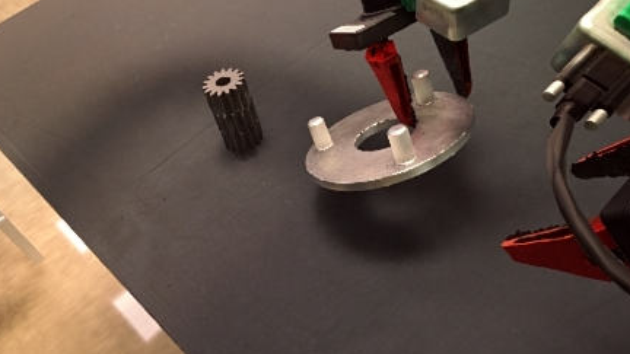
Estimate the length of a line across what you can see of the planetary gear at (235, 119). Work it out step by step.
True span ≈ 4.3 cm
Edge pixels: (218, 128), (256, 110)
Span in the image = √((256 - 218)² + (128 - 110)²) = 42 px
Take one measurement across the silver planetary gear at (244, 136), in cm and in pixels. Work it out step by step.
True span ≈ 4.2 cm
Edge pixels: (226, 145), (262, 129)
Span in the image = √((262 - 226)² + (145 - 129)²) = 39 px
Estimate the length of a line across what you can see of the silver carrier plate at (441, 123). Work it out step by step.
True span ≈ 13.8 cm
Edge pixels: (307, 172), (467, 100)
Span in the image = √((467 - 307)² + (172 - 100)²) = 175 px
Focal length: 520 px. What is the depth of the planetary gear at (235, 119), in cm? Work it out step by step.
Depth = focal length × true span / span in the image = 520 × 4.3 / 42 = 53.2 cm
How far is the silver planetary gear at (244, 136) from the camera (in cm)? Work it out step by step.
Depth = focal length × true span / span in the image = 520 × 4.2 / 39 = 56.0 cm
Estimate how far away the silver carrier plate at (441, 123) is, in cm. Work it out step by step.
Depth = focal length × true span / span in the image = 520 × 13.8 / 175 = 41.0 cm
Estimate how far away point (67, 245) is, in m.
1.819
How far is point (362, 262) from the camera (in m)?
0.424
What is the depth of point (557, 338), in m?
0.351
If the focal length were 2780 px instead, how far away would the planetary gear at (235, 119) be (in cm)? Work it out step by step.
Depth = focal length × true span / span in the image = 2780 × 4.3 / 42 = 284.6 cm
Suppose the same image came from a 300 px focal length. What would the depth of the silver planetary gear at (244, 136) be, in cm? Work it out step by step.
Depth = focal length × true span / span in the image = 300 × 4.2 / 39 = 32.3 cm
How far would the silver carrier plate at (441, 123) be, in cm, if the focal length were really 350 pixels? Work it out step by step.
Depth = focal length × true span / span in the image = 350 × 13.8 / 175 = 27.6 cm
